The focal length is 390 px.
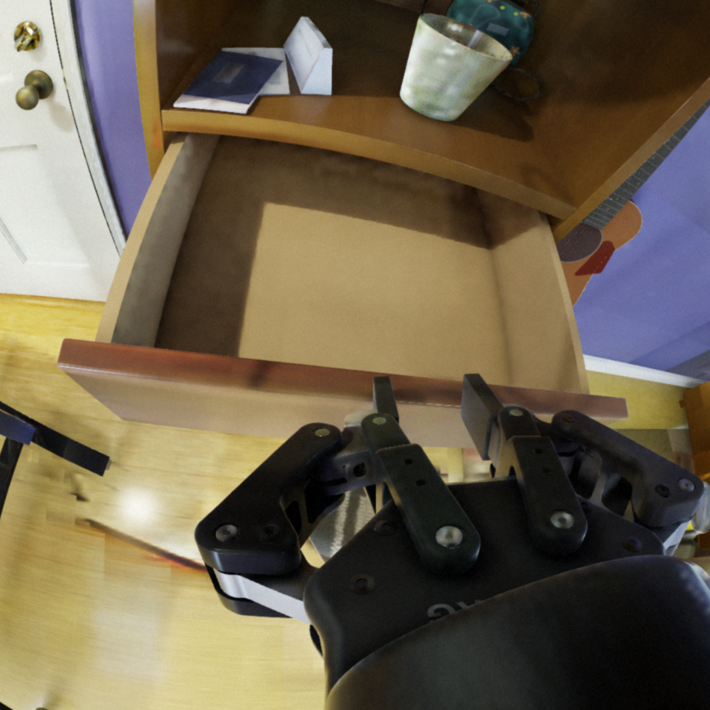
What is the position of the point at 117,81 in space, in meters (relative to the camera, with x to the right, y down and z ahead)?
(-0.422, -0.492, 0.494)

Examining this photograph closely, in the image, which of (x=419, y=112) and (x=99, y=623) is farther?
(x=99, y=623)

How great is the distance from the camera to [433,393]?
0.197 m

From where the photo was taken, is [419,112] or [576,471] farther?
[419,112]

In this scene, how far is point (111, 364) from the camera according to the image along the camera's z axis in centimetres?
15.9

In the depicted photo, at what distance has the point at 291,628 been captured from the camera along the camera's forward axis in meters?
1.009

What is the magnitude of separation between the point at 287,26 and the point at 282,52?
0.247ft

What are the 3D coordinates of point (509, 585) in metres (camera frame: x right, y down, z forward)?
(0.030, 0.044, 0.062)

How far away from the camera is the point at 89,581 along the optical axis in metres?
0.884

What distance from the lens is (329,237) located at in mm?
354

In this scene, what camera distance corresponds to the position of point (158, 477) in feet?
3.546

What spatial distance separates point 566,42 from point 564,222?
21.3 centimetres

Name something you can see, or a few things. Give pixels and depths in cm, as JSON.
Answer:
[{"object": "white wedge", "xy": [306, 42], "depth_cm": 24.1}, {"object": "cup", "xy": [444, 65], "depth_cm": 22.5}, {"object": "dark booklet", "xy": [227, 89], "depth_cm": 22.7}]

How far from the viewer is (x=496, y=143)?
0.292 metres

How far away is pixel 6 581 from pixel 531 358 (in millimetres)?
1568

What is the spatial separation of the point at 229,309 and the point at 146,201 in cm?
11.0

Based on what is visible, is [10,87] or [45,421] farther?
[45,421]

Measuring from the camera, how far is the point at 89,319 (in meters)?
1.191
